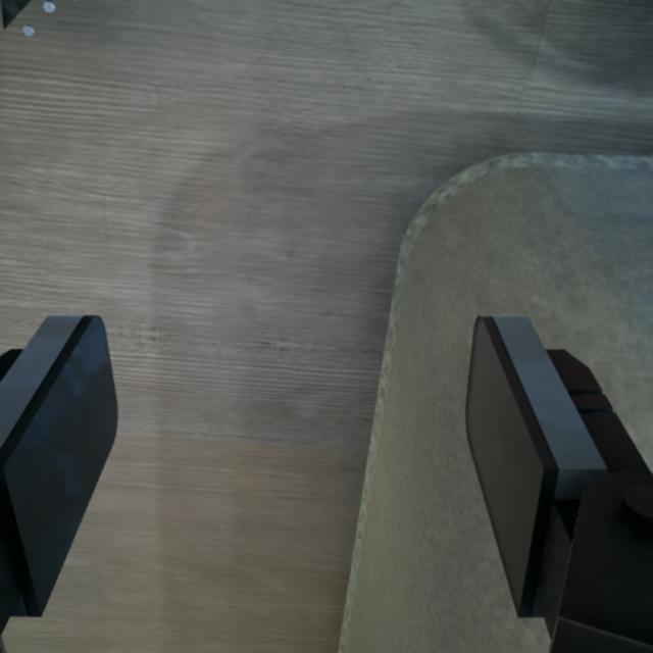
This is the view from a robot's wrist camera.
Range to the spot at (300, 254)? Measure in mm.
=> It's 572 millimeters away.
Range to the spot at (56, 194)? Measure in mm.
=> It's 544 millimeters away.
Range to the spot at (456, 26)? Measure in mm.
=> It's 490 millimeters away.
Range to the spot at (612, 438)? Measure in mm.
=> It's 90 millimeters away.
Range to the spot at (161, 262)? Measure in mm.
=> It's 573 millimeters away.
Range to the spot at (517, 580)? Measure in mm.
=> It's 89 millimeters away.
